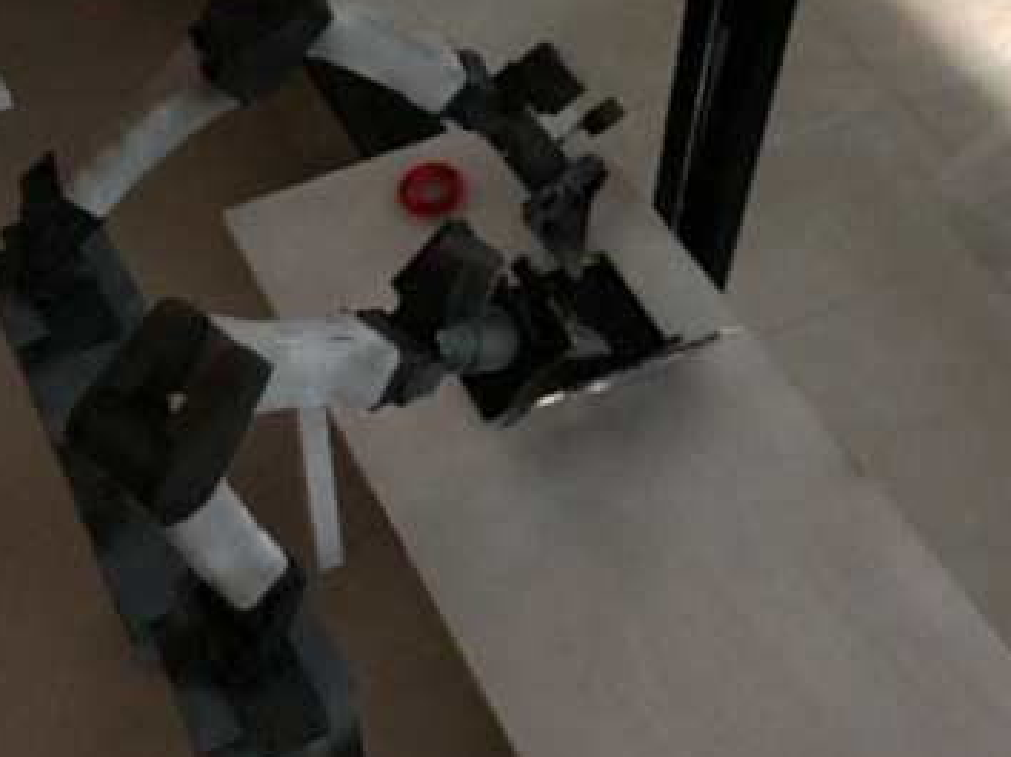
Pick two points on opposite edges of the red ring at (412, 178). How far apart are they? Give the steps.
Actual size: about 7.8 cm
Edges: (402, 202), (459, 174)
Size in the image = sqrt((459 - 402)^2 + (202 - 174)^2) = 64 px
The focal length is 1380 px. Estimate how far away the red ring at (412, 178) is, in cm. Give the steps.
Distance = focal length * actual size / size in the image = 1380 * 7.8 / 64 = 168.2 cm
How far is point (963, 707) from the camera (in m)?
1.232
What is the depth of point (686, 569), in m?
1.315
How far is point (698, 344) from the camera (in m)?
1.308
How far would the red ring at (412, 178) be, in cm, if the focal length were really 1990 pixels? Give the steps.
Distance = focal length * actual size / size in the image = 1990 * 7.8 / 64 = 242.5 cm
